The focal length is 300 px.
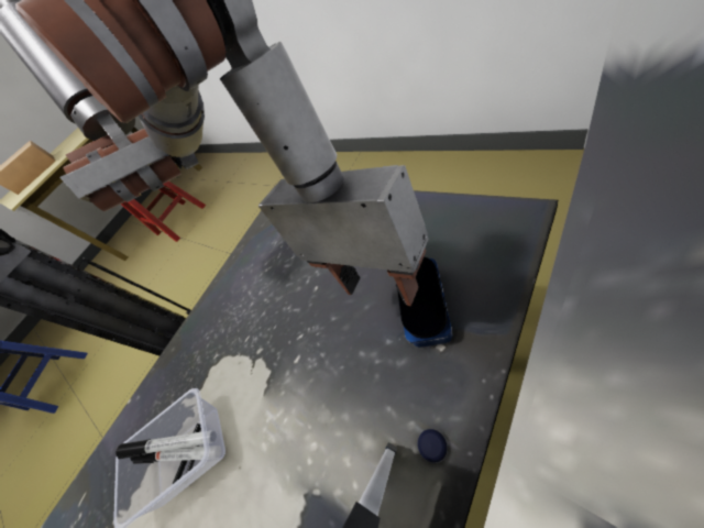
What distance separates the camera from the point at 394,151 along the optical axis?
1861mm

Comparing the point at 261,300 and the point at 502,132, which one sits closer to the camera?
the point at 261,300

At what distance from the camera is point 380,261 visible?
0.278 metres

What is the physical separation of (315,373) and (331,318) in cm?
9.0

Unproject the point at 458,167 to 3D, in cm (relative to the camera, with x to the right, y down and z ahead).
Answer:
(55.6, -50.4, 157.6)

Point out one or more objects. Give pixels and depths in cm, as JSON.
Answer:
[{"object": "white marker", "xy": [160, 457], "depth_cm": 45.7}, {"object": "clear plastic box", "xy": [142, 481], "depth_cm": 46.2}, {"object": "dark blue magnet", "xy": [430, 438], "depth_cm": 34.7}]

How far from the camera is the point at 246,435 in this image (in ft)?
1.500

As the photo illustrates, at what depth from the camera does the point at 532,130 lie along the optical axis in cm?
136.7

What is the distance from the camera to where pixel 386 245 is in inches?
10.03

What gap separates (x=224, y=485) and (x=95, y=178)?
0.442 m

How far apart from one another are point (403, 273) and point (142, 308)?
0.974 metres

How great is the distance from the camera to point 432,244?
497 millimetres

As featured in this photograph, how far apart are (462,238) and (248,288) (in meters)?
0.430

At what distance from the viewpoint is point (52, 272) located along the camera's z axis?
0.759m

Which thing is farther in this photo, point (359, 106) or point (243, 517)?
point (359, 106)

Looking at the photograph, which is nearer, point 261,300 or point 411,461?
point 411,461

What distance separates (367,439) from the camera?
38.5 centimetres

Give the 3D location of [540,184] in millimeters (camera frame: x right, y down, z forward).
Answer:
(831, -351, 1327)
